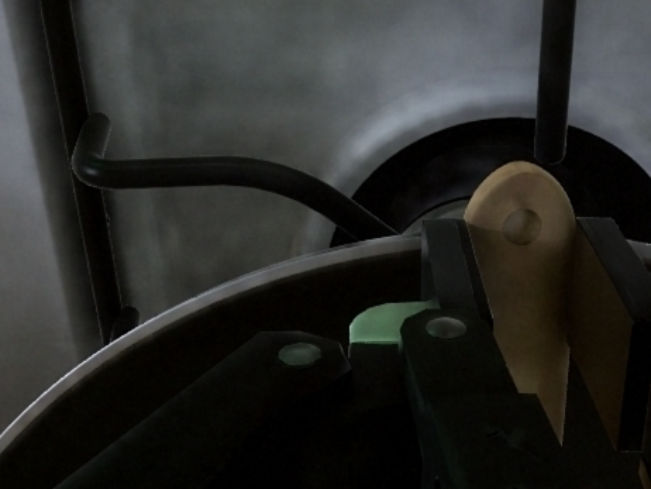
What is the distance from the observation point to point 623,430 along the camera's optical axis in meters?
0.141

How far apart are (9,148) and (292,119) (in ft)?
0.241

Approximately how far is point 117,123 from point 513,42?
105 mm

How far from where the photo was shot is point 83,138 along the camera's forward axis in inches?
9.48

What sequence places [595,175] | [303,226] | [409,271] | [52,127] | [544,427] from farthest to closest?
1. [595,175]
2. [303,226]
3. [52,127]
4. [409,271]
5. [544,427]

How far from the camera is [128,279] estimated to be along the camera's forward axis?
11.31 inches

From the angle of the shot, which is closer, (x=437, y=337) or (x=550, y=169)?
(x=437, y=337)

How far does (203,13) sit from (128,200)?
55 millimetres

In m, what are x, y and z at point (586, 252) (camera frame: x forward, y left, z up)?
(0.158, -0.041, -0.001)

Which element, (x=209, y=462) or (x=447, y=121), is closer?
(x=209, y=462)

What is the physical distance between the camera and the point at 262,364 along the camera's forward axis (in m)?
0.119

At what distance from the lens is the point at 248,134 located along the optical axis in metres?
0.278

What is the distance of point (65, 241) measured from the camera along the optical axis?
27.0 centimetres

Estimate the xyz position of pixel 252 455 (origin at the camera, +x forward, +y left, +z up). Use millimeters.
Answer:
(109, 8, -22)

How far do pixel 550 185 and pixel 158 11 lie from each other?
138mm

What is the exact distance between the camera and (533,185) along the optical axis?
160 millimetres

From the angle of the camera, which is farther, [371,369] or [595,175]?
[595,175]

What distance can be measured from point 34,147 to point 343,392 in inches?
6.24

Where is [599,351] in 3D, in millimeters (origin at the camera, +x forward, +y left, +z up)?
(151, -41, -16)

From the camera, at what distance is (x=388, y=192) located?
0.347 metres

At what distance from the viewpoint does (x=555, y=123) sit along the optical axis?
0.708ft

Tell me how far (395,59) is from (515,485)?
0.187 m

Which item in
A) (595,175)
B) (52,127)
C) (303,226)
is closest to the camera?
(52,127)
